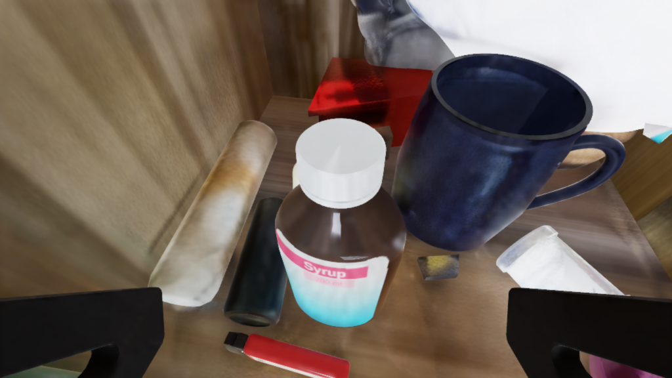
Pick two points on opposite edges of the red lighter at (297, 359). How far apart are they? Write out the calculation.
Actual span ~ 7.6 cm
Opposite edges: (225, 338), (348, 374)
Span in pixels = sqrt((348 - 225)**2 + (374 - 338)**2) = 128 px
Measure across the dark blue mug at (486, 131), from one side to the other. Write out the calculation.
Actual span ~ 10.5 cm
Opposite edges: (450, 59), (526, 209)
Span in pixels = sqrt((526 - 450)**2 + (209 - 59)**2) = 168 px
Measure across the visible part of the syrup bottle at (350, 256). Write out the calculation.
Actual span ~ 5.7 cm
Opposite edges: (280, 254), (401, 258)
Span in pixels = sqrt((401 - 280)**2 + (258 - 254)**2) = 121 px
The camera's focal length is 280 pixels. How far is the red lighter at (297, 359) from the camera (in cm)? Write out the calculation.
Distance = focal length * actual span / span in pixels = 280 * 7.6 / 128 = 16.6 cm
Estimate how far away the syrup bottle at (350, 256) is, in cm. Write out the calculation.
Distance = focal length * actual span / span in pixels = 280 * 5.7 / 121 = 13.2 cm
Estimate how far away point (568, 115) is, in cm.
15.3
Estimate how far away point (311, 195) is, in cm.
10.0
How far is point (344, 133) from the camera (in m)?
0.10
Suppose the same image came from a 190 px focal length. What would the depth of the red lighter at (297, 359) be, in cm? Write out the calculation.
Distance = focal length * actual span / span in pixels = 190 * 7.6 / 128 = 11.3 cm
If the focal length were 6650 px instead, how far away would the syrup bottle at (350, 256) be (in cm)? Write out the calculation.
Distance = focal length * actual span / span in pixels = 6650 * 5.7 / 121 = 313.3 cm
